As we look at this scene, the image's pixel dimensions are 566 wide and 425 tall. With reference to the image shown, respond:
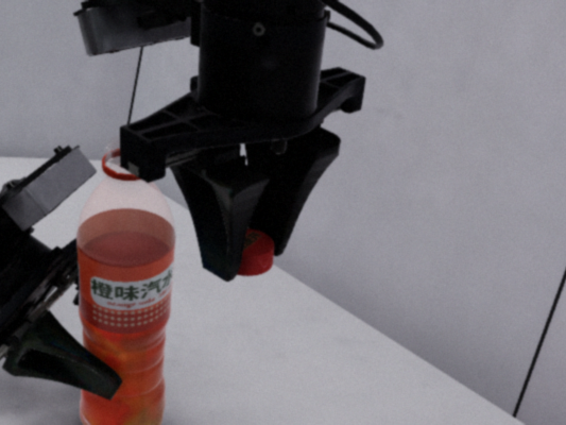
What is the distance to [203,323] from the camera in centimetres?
79.2

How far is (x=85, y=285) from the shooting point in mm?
479

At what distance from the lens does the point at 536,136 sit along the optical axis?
2.531 feet

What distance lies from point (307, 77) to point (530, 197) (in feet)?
1.662

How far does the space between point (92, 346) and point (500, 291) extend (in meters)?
0.468

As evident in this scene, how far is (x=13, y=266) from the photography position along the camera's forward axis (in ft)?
1.642

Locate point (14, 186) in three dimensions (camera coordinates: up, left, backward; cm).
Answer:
(1.6, 16.8, -47.3)

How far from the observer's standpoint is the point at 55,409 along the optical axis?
587mm

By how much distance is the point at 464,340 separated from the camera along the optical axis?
0.839m

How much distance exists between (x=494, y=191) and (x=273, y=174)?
0.471 m

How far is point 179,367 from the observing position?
27.32 inches

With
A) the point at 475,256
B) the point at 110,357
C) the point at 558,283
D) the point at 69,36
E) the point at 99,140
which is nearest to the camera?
the point at 110,357

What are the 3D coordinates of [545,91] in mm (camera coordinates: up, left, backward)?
(122, -265, -763)

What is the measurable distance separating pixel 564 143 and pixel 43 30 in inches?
32.00

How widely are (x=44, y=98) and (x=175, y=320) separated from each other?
0.596 metres

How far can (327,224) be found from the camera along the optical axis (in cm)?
96.6

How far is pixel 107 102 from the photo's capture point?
129.2 cm

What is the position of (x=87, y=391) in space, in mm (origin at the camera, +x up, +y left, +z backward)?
(-127, 139, -538)

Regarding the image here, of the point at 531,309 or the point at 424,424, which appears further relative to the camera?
the point at 531,309

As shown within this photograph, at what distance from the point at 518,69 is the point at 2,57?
0.778 m

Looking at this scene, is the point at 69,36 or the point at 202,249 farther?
the point at 69,36

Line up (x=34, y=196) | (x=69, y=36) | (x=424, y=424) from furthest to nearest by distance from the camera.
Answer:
(x=69, y=36) > (x=424, y=424) > (x=34, y=196)

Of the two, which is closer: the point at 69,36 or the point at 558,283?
the point at 558,283
